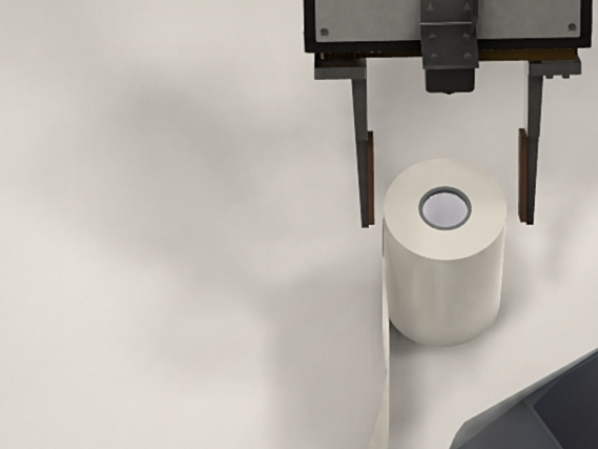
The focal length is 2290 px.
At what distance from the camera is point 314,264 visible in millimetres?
1251

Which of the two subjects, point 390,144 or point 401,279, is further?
point 390,144

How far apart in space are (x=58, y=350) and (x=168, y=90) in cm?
18.1

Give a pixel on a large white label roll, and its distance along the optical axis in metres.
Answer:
(449, 285), 1.168 metres

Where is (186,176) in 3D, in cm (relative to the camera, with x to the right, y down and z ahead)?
(-6.3, -2.7, 128.7)

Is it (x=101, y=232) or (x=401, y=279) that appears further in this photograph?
(x=101, y=232)

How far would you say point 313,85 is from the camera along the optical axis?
1.32 meters

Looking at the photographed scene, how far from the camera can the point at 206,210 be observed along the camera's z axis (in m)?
1.27

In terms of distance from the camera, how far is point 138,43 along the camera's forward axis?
4.398 feet

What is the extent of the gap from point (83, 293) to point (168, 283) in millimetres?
47

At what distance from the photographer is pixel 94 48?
52.73 inches

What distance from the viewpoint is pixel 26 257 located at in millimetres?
1260

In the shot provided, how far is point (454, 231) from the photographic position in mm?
1158

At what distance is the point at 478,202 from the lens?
116.7cm

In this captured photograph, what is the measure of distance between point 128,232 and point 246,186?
71 millimetres

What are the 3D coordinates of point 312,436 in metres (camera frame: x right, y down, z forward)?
(0.007, 0.110, 1.192)

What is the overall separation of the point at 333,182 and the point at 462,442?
0.892 ft
